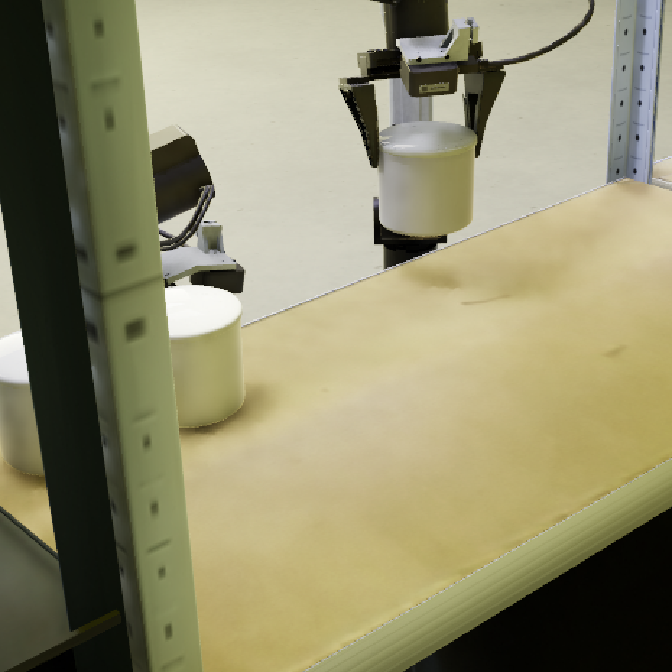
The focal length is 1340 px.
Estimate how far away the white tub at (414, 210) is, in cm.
121.3
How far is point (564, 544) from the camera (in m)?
0.908
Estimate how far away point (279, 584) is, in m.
0.851
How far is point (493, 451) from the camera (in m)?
0.981
